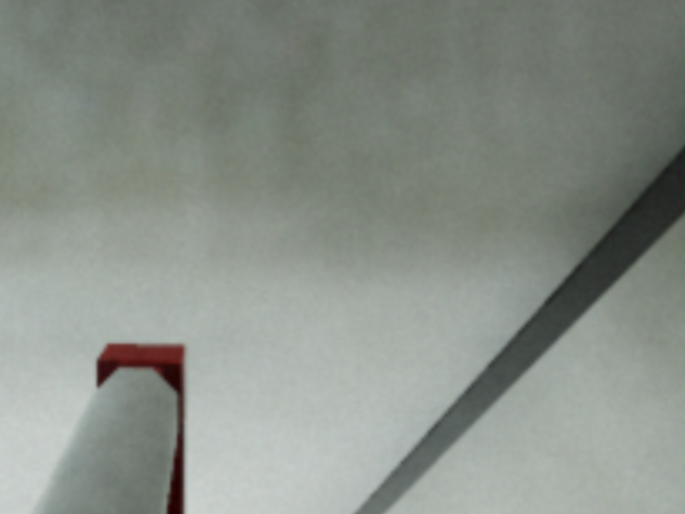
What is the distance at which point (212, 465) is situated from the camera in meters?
1.998

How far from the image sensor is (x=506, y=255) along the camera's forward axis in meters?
1.326

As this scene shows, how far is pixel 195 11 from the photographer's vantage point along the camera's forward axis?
749 mm

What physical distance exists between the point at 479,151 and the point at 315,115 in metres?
0.291

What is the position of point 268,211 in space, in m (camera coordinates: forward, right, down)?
(1.097, -0.136, -0.086)

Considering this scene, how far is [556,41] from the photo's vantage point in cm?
91.4

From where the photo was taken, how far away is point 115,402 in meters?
0.096

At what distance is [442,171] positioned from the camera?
109.4 cm

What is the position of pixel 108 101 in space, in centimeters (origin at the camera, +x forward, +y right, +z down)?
(83.6, -33.9, -22.5)

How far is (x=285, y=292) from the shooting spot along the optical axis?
1307mm

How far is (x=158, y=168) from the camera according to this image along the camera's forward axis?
3.158 feet

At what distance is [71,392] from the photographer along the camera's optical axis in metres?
1.511

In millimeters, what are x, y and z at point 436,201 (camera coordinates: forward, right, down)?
(1155, 151, -109)

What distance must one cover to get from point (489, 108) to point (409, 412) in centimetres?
107.6
